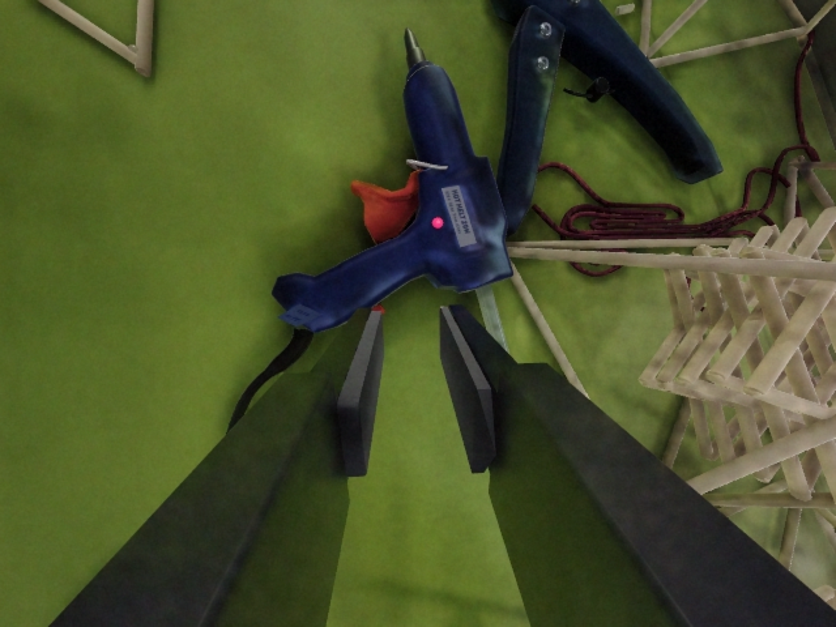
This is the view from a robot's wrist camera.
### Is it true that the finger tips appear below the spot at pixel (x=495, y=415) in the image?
No.

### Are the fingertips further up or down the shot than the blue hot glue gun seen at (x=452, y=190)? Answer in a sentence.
The fingertips are further down in the shot.

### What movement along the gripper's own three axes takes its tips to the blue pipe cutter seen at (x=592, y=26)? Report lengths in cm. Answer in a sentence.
The three-part move needed to put the fingertips on the blue pipe cutter is 10.8 centimeters right, 13.8 centimeters up and 11.6 centimeters forward.

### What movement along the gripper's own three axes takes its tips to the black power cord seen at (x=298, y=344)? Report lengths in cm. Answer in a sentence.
The three-part move needed to put the fingertips on the black power cord seen at (x=298, y=344) is 4.8 centimeters left, 1.9 centimeters down and 3.3 centimeters forward.

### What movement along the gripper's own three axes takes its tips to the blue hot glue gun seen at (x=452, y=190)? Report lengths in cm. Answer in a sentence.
The three-part move needed to put the fingertips on the blue hot glue gun seen at (x=452, y=190) is 2.1 centimeters right, 4.5 centimeters up and 5.7 centimeters forward.

